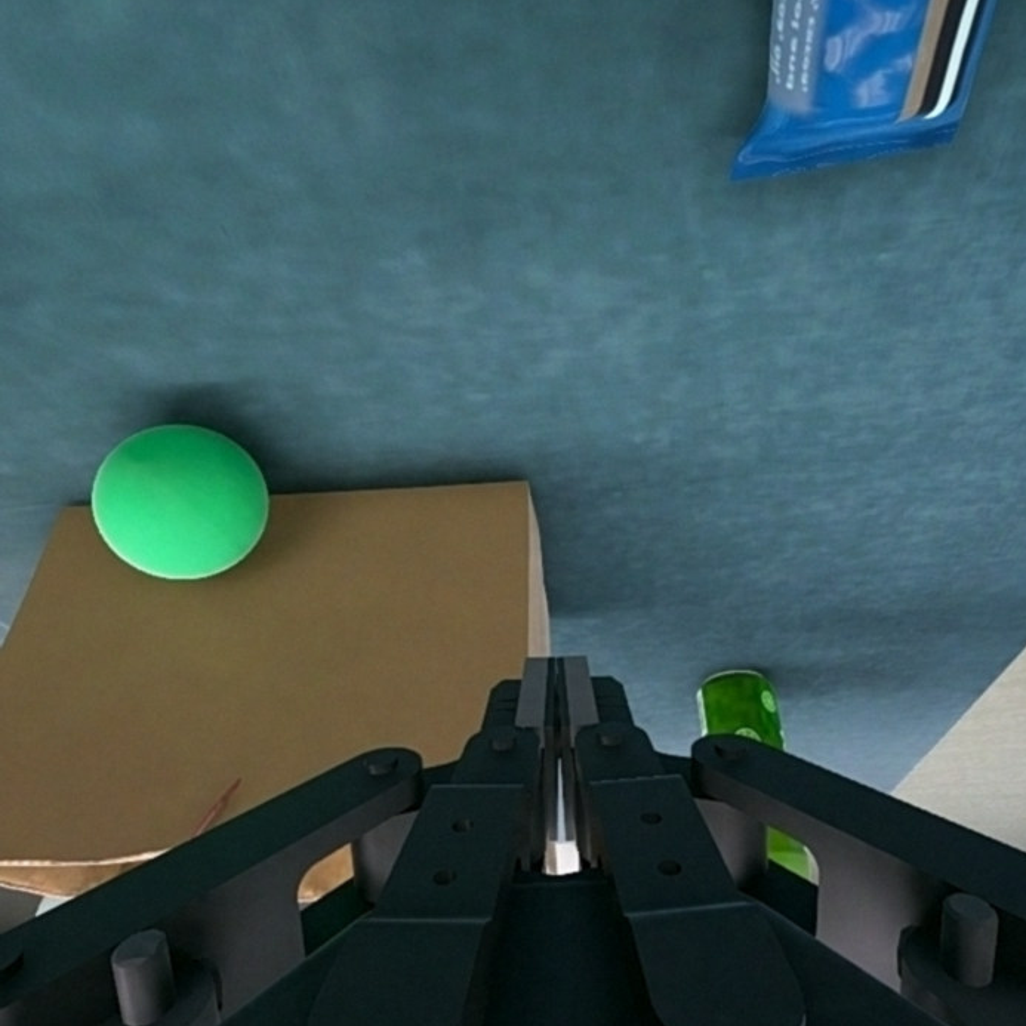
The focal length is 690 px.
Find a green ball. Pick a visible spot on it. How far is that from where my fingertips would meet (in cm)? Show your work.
Where the fingertips would meet: pixel (558, 710), depth ≈ 15.1 cm
Green ball: pixel (205, 505), depth ≈ 26.4 cm
Ahead = object depth − fingertip depth = 26.4 − 15.1 = 11.3 cm
Right of the fingertips ≈ -13.6 cm
Down from the fingertips ≈ -5.1 cm
Distance = √(ahead² + right² + down²) = √(11.3² + (-13.6)² + (-5.1)²) = 18.4 cm
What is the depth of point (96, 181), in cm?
21.3
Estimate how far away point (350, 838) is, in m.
0.095
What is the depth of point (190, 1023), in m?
0.071
